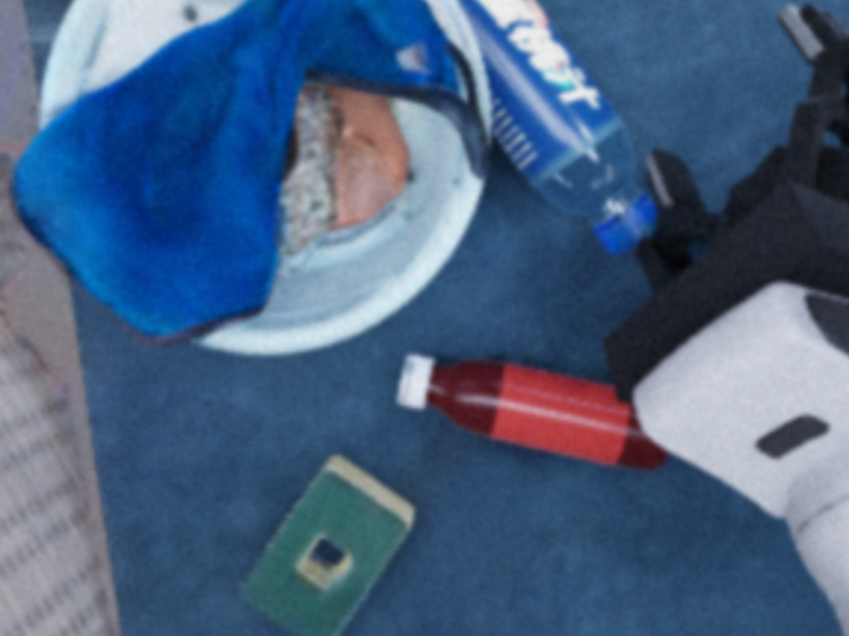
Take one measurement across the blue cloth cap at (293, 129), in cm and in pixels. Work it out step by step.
True span ≈ 24.9 cm
Edge pixels: (71, 280), (441, 29)
Span in the image = √((441 - 71)² + (280 - 29)²) = 447 px
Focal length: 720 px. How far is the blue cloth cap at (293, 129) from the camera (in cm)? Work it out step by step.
Distance from the camera = focal length × true span / span in the image = 720 × 24.9 / 447 = 40.1 cm
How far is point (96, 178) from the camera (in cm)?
41.1
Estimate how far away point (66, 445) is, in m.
0.624
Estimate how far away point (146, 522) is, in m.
0.518
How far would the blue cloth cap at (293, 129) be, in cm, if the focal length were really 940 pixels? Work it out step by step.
Distance from the camera = focal length × true span / span in the image = 940 × 24.9 / 447 = 52.4 cm
